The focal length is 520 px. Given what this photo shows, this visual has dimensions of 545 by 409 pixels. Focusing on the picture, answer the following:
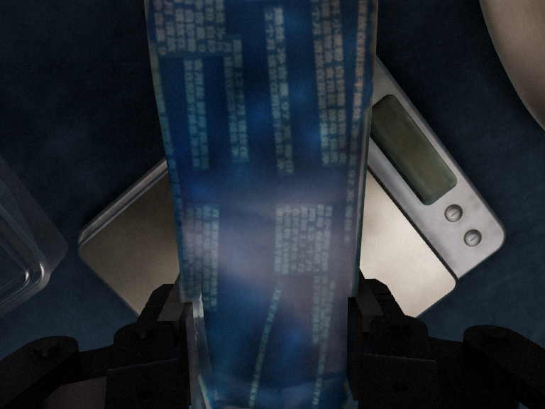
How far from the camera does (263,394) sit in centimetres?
13.9

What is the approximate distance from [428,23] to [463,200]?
0.207 ft

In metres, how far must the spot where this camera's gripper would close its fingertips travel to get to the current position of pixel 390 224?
0.055

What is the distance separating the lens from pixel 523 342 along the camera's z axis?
0.103 metres

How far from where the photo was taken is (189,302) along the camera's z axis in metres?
0.127

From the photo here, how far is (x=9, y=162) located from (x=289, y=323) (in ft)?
0.409

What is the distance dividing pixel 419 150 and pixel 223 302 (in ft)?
0.303

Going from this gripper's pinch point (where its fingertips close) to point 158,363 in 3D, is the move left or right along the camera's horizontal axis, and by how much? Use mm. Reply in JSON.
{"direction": "left", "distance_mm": 19}

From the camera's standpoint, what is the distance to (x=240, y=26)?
111 millimetres

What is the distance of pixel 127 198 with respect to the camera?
0.183 meters

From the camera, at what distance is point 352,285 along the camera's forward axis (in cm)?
12.7

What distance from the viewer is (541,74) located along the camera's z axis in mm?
151

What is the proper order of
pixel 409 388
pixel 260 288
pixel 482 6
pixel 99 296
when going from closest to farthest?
pixel 409 388, pixel 260 288, pixel 482 6, pixel 99 296

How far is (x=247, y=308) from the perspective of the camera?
0.423ft

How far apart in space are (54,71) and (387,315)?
14.1 cm

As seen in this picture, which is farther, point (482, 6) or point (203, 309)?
point (482, 6)

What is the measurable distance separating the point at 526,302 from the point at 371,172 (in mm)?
90

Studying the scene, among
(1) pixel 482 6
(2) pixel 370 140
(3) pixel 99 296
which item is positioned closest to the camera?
(1) pixel 482 6

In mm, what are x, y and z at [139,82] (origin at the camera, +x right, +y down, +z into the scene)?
(-47, -43, 183)

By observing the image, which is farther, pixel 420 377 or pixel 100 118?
pixel 100 118

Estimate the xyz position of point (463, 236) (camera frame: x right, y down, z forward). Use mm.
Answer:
(69, 11, 189)

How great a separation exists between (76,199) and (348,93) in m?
0.121

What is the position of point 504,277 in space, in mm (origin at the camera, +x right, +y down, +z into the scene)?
(91, 29, 204)

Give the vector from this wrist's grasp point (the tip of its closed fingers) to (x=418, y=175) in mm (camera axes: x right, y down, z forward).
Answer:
(52, -39, 32)

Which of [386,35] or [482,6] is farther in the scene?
[386,35]

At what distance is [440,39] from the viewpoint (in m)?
0.182

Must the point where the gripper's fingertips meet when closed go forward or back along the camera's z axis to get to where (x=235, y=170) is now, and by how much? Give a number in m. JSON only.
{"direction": "back", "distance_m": 0.032}
